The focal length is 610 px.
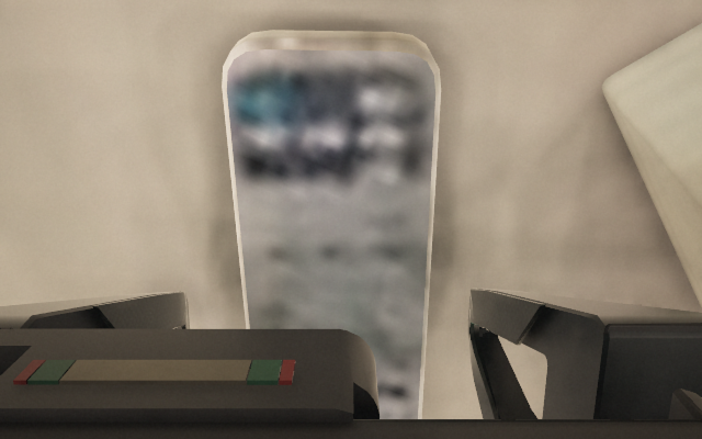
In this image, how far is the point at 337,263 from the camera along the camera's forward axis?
0.15 m

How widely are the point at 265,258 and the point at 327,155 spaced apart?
0.03 meters

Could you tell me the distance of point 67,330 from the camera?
86 mm

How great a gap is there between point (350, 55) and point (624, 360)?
7.6 cm

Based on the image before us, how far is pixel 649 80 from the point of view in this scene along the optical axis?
148 millimetres

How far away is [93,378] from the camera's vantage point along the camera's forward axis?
73 mm

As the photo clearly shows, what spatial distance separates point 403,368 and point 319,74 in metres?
0.08

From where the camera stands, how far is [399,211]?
141 mm

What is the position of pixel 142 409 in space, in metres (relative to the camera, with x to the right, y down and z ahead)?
(-0.023, 0.021, 0.068)

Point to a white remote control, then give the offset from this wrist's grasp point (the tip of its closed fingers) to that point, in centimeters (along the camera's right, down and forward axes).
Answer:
(357,159), offset (0.7, -4.0, -3.2)

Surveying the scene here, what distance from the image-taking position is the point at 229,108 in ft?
0.43

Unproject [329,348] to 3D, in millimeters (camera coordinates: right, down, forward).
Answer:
(-3, 17, 81)

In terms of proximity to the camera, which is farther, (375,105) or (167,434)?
(375,105)

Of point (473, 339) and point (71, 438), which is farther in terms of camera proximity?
point (473, 339)

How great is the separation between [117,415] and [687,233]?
14.3 cm

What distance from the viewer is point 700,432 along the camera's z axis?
0.07 meters

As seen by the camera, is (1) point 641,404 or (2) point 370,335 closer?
(1) point 641,404

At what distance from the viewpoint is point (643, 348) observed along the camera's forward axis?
0.290 ft
